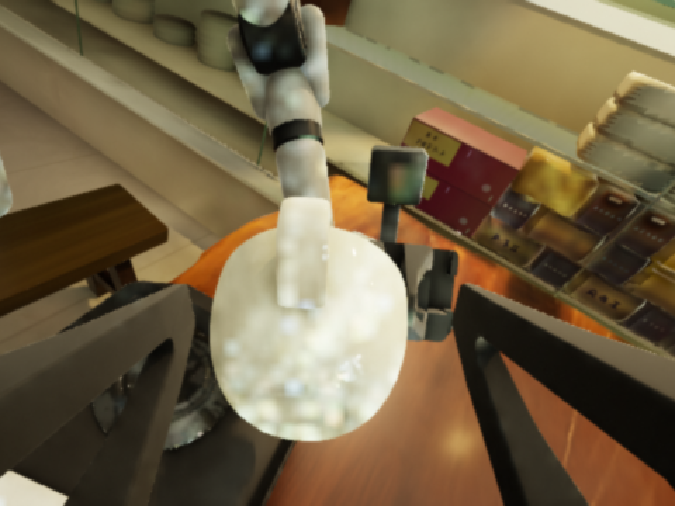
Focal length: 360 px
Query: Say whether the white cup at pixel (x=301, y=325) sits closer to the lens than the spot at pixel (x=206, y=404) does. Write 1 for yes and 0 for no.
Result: 1
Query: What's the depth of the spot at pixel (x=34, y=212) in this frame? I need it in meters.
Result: 0.871 m
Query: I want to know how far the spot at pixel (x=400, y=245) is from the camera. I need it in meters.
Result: 0.263 m
